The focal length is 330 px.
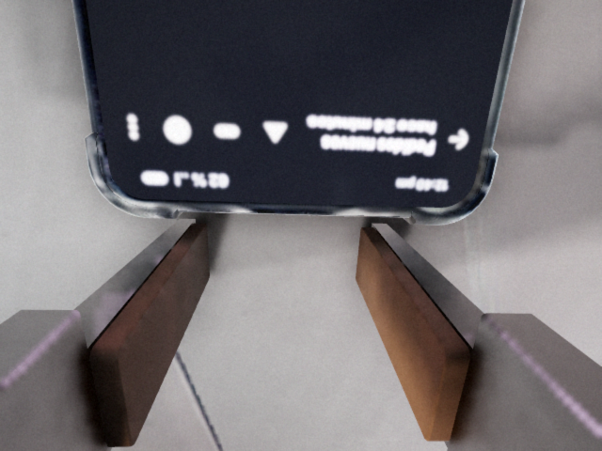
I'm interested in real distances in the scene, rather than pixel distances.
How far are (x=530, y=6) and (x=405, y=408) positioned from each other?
11.1cm

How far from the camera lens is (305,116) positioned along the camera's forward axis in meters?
0.061

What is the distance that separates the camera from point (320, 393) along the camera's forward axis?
0.327 feet

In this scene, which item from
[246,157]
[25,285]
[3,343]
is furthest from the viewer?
[25,285]

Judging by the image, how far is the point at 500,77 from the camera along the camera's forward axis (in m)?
0.061

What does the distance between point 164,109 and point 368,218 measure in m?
0.052

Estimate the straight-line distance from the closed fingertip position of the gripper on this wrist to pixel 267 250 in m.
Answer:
0.004

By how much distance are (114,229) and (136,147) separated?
29 millimetres

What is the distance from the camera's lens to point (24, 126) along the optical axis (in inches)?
2.83

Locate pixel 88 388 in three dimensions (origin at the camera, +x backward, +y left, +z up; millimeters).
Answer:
(-37, 24, -18)

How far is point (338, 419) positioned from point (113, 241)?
84 mm

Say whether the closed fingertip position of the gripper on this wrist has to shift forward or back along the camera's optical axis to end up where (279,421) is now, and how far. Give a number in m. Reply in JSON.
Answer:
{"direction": "forward", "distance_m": 0.018}

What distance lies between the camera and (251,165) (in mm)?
64

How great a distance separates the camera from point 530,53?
0.073m

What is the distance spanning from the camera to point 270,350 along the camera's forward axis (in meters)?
0.094

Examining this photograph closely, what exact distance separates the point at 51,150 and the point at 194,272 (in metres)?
0.043

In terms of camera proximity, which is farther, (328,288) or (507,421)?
(328,288)

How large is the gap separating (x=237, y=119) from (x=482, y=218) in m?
0.065

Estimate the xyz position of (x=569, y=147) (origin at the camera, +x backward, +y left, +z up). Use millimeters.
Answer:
(-80, -65, 19)

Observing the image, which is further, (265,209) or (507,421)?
(265,209)

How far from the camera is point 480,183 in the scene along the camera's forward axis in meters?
0.067

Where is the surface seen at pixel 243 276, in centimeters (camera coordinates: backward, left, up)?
(-8.6, 1.5, -1.3)

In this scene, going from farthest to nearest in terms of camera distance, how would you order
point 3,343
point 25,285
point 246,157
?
point 25,285, point 246,157, point 3,343

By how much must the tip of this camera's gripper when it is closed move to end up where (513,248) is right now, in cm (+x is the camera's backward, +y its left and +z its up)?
(-0.4, -6.1, 0.1)

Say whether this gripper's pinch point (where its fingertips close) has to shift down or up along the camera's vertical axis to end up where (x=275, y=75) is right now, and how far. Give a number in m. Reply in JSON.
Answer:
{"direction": "up", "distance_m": 0.034}

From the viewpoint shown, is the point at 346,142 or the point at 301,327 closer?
the point at 346,142

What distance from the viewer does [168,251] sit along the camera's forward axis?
0.062 metres
